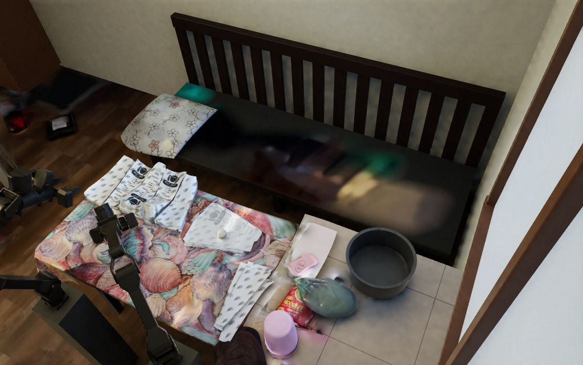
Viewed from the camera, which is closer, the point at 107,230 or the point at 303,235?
the point at 107,230

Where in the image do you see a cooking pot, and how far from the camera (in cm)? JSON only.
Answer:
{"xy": [386, 254], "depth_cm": 184.2}

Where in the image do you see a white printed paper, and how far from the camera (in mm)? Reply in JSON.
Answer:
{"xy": [251, 275], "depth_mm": 1793}

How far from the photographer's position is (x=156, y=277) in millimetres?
1839

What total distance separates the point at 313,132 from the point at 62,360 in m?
1.866

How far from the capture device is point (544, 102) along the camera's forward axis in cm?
109.3

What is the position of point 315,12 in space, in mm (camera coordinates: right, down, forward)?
(127, -909, 2477)

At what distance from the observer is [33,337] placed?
2.457m

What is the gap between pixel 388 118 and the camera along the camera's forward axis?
2.692 meters

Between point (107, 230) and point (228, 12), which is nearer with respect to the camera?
point (107, 230)

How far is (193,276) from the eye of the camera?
72.16 inches

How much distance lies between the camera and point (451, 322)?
118.6 cm

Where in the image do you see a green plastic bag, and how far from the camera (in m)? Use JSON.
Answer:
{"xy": [323, 303], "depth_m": 1.654}

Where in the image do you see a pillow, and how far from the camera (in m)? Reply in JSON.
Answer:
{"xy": [160, 131], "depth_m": 2.790}

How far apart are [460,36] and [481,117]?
1.606ft

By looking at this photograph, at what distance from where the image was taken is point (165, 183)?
2.110m

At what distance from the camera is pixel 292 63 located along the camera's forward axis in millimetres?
2708

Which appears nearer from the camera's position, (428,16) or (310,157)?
(428,16)

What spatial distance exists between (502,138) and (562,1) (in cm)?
74.7

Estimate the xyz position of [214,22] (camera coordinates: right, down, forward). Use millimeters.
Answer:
(-468, -968, 2798)

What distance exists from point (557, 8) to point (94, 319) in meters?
2.191
